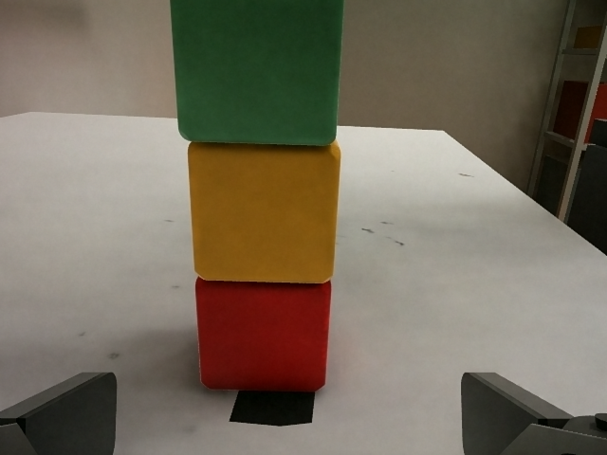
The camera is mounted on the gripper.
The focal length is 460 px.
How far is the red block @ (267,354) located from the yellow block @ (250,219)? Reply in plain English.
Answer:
I'd say 54 mm.
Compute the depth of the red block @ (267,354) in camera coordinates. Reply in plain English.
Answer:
Roughly 168 mm from the viewpoint.
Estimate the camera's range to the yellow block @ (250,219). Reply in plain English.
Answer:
147 mm, roughly.
